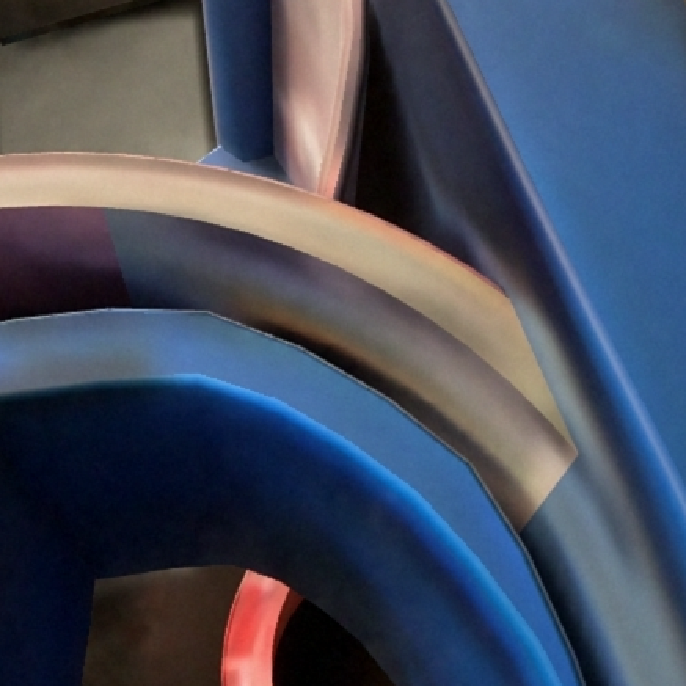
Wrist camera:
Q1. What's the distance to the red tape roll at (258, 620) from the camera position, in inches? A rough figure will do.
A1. 9 in

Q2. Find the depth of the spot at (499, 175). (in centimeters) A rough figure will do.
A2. 5 cm

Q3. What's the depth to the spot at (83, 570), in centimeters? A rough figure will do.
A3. 9 cm

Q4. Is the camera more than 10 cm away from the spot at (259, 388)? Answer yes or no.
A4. No

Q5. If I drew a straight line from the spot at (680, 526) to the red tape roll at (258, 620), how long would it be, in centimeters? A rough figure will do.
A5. 19 cm

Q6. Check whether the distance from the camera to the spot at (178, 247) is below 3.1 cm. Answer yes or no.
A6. No

